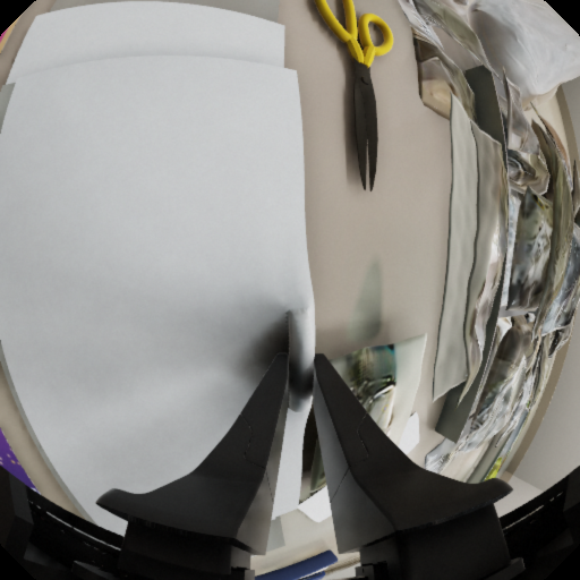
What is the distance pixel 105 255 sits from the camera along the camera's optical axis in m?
0.078

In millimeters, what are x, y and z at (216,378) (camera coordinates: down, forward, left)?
(36, 101, 30)

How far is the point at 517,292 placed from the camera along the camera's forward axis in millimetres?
187

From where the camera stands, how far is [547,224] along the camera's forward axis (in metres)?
0.169

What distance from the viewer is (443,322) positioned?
19.0 cm

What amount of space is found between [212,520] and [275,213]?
98mm

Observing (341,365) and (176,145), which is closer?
(176,145)

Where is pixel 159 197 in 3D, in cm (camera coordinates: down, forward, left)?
(-3.3, 8.3, 4.6)

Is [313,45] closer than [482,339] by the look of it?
Yes

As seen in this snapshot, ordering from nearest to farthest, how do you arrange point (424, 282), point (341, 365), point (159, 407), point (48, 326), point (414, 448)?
1. point (48, 326)
2. point (159, 407)
3. point (341, 365)
4. point (424, 282)
5. point (414, 448)

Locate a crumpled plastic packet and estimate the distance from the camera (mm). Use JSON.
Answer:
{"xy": [526, 141], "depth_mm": 160}

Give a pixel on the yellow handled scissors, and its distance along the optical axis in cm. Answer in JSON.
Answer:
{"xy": [360, 86], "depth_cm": 12.1}

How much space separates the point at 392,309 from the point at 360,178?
86 mm

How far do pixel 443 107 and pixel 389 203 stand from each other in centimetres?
11.9

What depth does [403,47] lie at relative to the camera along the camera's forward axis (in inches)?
5.48

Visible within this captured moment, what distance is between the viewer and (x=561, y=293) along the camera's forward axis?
0.598ft

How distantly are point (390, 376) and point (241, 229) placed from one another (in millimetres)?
114

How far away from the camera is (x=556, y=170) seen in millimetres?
137

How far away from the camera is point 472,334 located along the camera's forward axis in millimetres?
172
